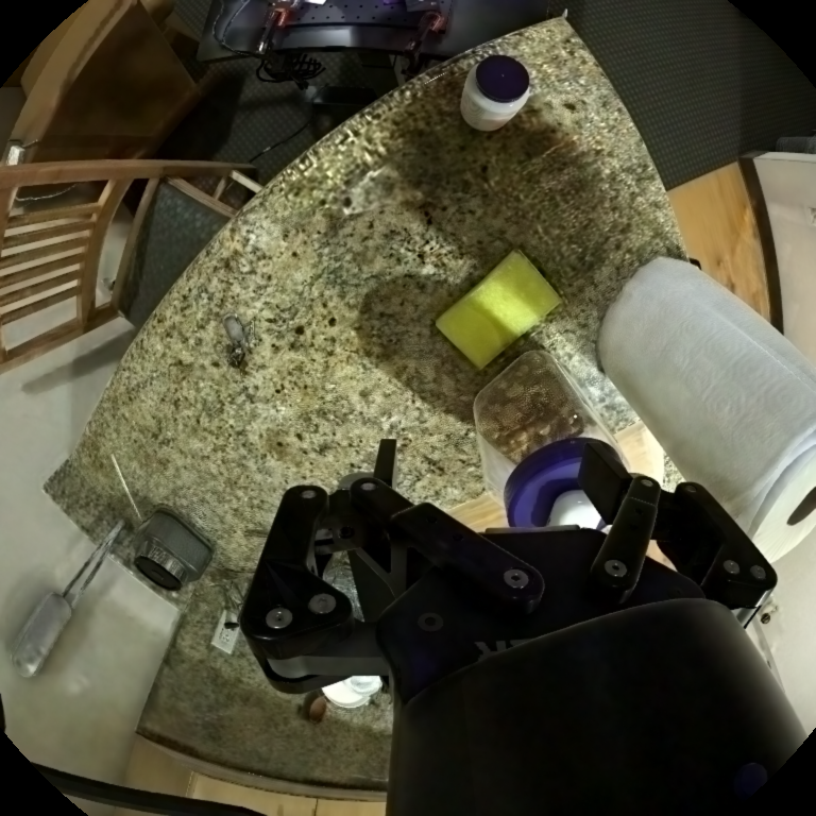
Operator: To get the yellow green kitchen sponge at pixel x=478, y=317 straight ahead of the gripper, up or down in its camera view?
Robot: up
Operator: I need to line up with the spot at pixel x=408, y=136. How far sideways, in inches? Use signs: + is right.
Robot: -1.8
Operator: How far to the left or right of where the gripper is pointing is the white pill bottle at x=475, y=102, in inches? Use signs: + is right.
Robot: +0.3
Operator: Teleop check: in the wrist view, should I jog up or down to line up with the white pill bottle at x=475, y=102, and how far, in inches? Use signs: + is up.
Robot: +8.8
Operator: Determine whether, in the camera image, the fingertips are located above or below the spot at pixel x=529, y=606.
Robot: Above.
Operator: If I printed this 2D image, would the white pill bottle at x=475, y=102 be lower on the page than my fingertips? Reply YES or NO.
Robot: NO.
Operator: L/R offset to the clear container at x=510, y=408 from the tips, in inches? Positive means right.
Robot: +2.1
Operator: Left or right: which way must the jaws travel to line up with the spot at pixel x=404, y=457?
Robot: left
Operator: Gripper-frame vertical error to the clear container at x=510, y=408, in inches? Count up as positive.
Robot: -1.5
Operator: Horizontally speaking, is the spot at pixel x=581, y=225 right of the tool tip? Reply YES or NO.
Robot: YES.
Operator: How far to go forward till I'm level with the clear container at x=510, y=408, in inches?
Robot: 6.5
